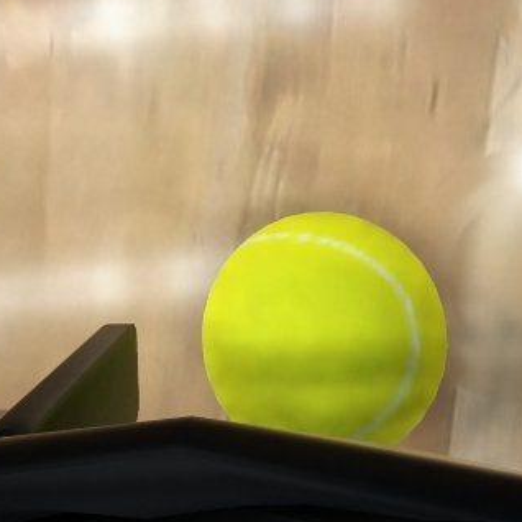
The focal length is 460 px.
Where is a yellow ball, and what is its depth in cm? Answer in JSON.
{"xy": [355, 350], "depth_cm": 9.3}
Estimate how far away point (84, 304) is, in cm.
15.5
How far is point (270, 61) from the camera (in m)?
0.146
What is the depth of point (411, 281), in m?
0.105
